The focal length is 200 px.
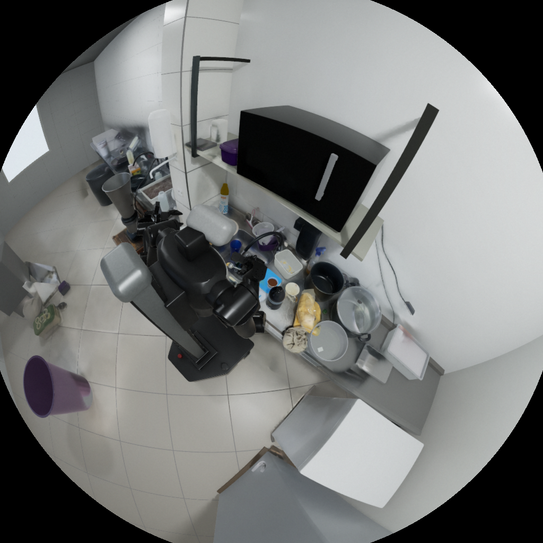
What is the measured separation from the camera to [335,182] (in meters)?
0.56

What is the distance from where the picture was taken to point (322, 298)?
1.18 metres

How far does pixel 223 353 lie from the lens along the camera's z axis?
1.44 metres

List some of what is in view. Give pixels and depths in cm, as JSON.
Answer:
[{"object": "grey cloth", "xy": [295, 339], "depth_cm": 104.7}, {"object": "microwave", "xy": [321, 156], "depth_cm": 52.6}, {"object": "grey blender", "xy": [129, 225], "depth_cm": 154.8}, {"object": "black pot", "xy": [320, 278], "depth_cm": 133.8}, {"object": "purple bin", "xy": [80, 385], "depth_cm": 99.8}]

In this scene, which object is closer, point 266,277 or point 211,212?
point 211,212

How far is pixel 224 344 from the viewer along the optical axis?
148.1cm

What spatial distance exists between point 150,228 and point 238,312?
48.4 cm

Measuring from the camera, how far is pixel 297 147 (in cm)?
55.1

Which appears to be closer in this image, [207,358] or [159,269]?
[159,269]

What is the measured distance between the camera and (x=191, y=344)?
985mm

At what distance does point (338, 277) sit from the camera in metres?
1.24

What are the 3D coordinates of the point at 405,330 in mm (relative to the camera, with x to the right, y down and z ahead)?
(900, 392, 1083)

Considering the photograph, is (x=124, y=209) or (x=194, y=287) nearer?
(x=194, y=287)

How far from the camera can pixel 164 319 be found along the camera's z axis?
0.60 m

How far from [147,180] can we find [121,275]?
5.804ft

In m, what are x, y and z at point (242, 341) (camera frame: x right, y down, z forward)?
(-0.232, 0.561, 1.524)

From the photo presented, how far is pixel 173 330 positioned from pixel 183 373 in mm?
848

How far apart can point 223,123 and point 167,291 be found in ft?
2.98
